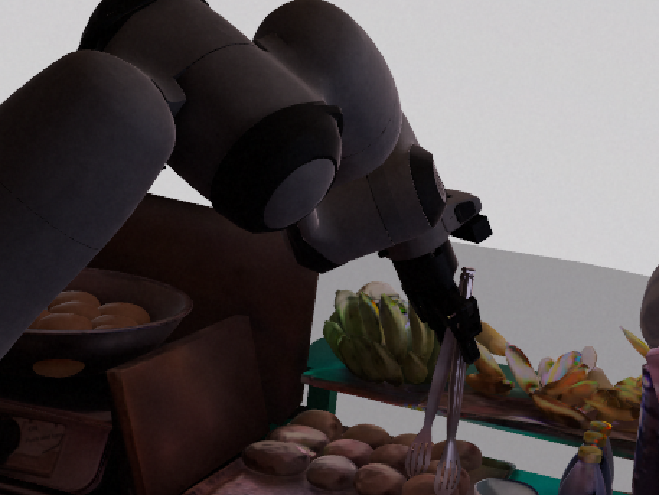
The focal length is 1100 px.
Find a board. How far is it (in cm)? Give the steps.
Pixel: (205, 378)
Endpoints: (159, 347), (212, 470)
Span in the image = √((212 − 159)² + (470 − 347)²) = 134 px
Actual span ≈ 18.9 cm
Distance from the camera = focal length × actual span / span in the image = 1100 × 18.9 / 134 = 155.1 cm
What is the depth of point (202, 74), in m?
0.77
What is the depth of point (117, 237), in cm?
174.6
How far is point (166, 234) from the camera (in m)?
1.71
